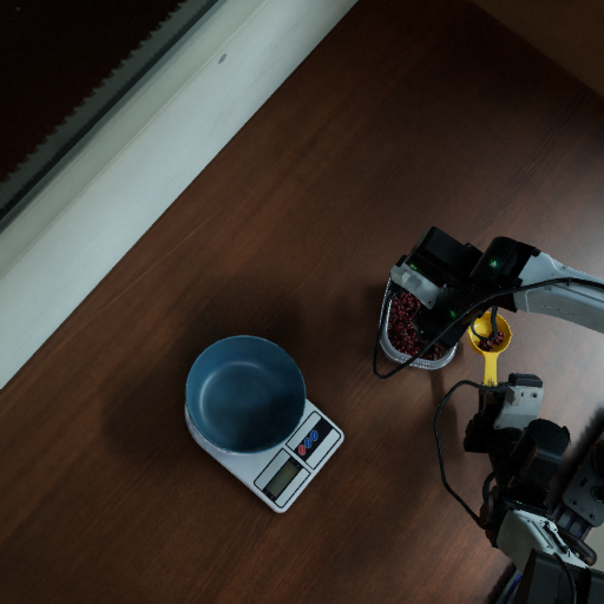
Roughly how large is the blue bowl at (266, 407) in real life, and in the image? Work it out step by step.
Physical size ~ 16.6 cm
Edges: (185, 394), (305, 394)
Apparent size = 305 - 185 = 120 px
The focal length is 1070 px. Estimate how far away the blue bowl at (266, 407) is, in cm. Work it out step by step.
Depth = focal length * physical size / apparent size = 1070 * 16.6 / 120 = 148.0 cm
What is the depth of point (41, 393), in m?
1.525
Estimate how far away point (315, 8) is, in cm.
162.6
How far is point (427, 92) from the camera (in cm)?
180.7
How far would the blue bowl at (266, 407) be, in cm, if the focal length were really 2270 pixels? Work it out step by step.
Depth = focal length * physical size / apparent size = 2270 * 16.6 / 120 = 314.0 cm
